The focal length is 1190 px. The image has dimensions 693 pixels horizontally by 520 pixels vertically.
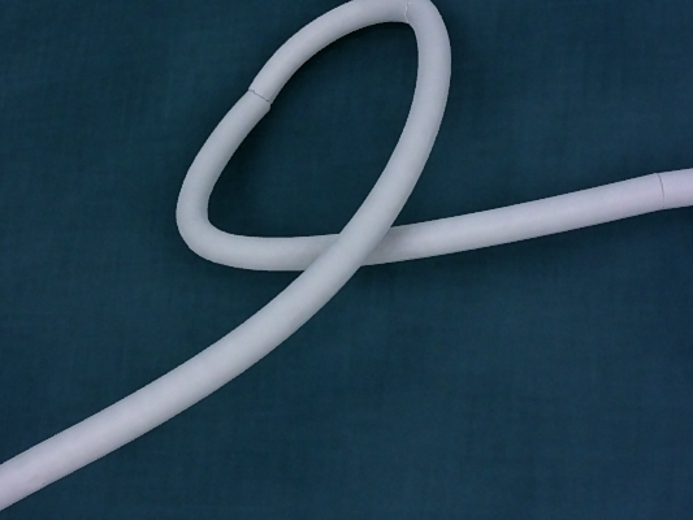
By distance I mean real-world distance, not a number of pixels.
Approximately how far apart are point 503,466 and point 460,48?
0.09m

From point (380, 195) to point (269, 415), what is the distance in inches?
2.51

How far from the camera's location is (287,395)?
0.796 feet

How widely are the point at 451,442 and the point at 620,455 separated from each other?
0.105ft

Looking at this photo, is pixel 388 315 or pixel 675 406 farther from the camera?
pixel 388 315

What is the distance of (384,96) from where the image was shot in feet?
0.83

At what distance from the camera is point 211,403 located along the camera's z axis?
248mm

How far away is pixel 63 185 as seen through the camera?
27.3cm

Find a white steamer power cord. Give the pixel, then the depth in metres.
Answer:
(311, 286), 0.190 metres

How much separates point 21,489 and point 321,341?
0.261ft

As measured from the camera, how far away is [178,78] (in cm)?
27.0

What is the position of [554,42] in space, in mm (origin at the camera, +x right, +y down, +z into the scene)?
(43, -45, 244)

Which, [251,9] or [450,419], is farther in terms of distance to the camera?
[251,9]

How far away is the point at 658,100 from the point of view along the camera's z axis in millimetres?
234

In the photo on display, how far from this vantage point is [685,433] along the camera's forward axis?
0.22 m

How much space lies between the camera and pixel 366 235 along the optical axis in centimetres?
19.6

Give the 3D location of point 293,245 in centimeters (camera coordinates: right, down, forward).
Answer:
(-1.0, -0.3, 21.3)
